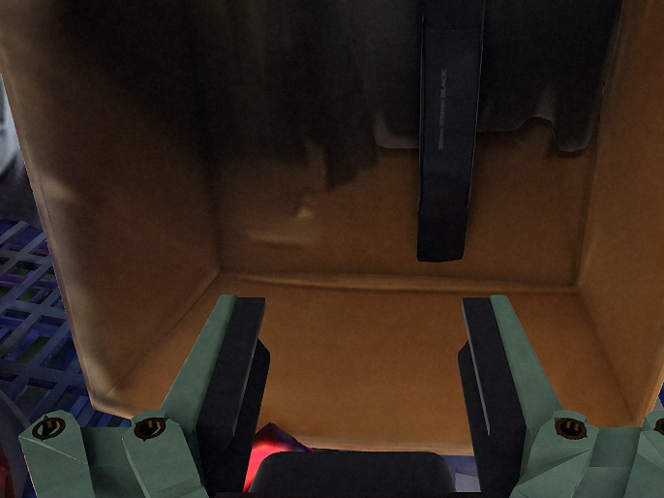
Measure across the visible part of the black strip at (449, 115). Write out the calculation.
Physical span ≈ 3.9 cm
Endpoints: (420, 114), (477, 117)
Span in pixels = √((477 − 420)² + (117 − 114)²) = 57 px
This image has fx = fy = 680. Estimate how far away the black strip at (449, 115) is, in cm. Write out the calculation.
Distance from the camera = focal length × physical span / span in pixels = 680 × 3.9 / 57 = 46.5 cm
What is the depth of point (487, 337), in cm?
16.8
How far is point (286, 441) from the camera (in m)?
0.40
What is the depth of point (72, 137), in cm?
36.4
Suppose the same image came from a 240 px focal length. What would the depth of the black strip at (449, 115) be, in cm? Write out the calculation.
Distance from the camera = focal length × physical span / span in pixels = 240 × 3.9 / 57 = 16.4 cm
